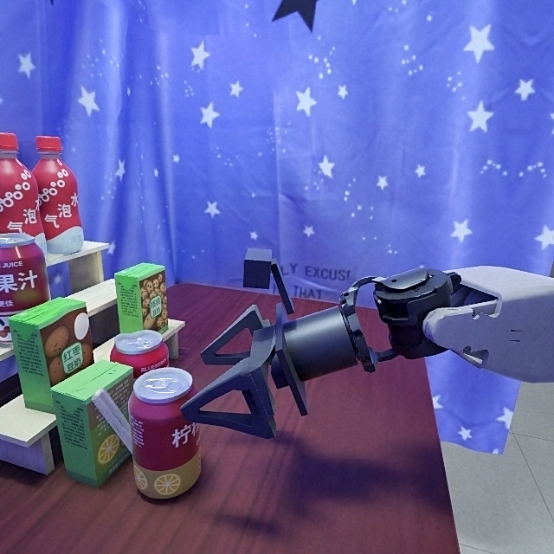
(1) If you measured straight from the green drink carton at [146, 307] to pixel [474, 552] with a ruler, what would you get?
1) 120.4 centimetres
2) 60.9 centimetres
Solution: 1
(2) Is the red can at [155, 433] nearer to the point the photo was taken from than pixel [383, 380]?
1) No
2) Yes
Solution: 2
(3) What's the 3D distance the red can at [155, 433] to pixel [186, 391]?
1) 1.5 centimetres
2) 2.6 centimetres
3) 7.4 centimetres
4) 4.4 centimetres
Solution: 4
(4) what depth is the green drink carton at [146, 307] at
1) 53.3 centimetres
2) 34.9 centimetres
Solution: 1
